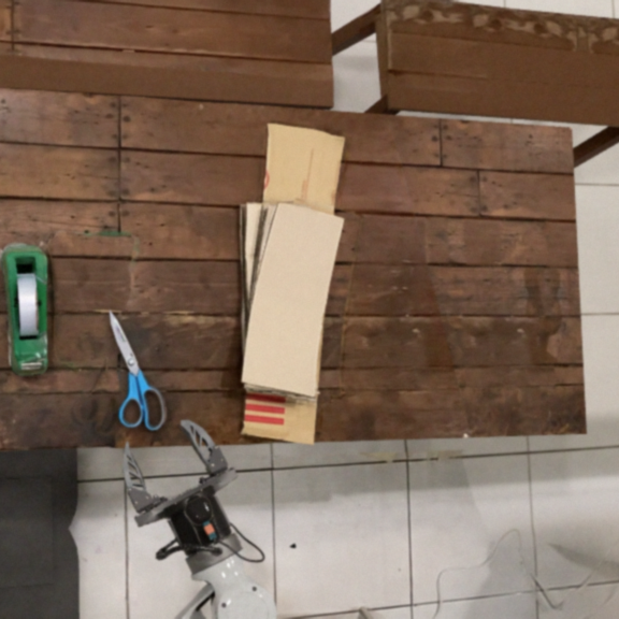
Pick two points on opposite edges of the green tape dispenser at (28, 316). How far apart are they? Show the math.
True span ~ 22.4 cm
Edges: (20, 243), (35, 374)
Span in the image = sqrt((35 - 20)**2 + (374 - 243)**2) = 132 px
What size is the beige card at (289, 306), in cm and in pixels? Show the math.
True span ~ 31.9 cm
Edges: (276, 388), (306, 208)
Span in the image = sqrt((306 - 276)**2 + (388 - 208)**2) = 182 px
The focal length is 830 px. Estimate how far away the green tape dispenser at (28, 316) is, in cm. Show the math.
Depth = focal length * true span / span in the image = 830 * 22.4 / 132 = 140.8 cm
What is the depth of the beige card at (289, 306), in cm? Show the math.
Depth = focal length * true span / span in the image = 830 * 31.9 / 182 = 145.5 cm
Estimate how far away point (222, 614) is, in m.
1.04
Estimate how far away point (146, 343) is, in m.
1.42
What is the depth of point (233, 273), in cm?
146.4
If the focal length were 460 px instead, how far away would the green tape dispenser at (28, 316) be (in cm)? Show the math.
Depth = focal length * true span / span in the image = 460 * 22.4 / 132 = 78.1 cm
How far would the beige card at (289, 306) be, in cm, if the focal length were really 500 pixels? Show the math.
Depth = focal length * true span / span in the image = 500 * 31.9 / 182 = 87.6 cm
